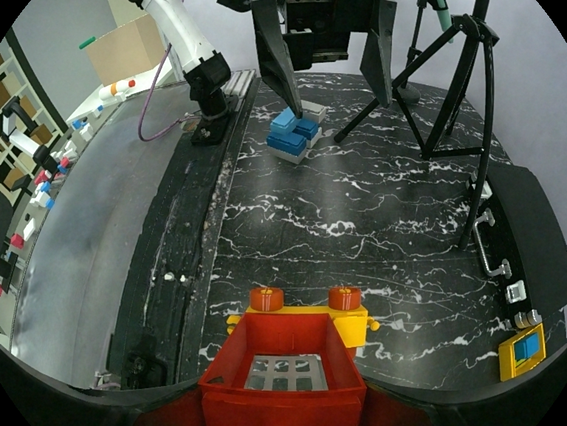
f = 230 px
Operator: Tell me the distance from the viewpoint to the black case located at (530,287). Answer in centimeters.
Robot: I'd estimate 17.4 centimeters.
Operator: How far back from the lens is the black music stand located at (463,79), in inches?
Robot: Somewhere near 8.2 inches.
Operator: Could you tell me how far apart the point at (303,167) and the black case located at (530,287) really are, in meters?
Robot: Around 0.430 meters, point to point.
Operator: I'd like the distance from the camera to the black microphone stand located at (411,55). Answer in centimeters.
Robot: About 41.5 centimeters.
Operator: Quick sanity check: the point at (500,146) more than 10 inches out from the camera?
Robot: yes
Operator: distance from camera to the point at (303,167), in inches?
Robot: That's 15.5 inches.
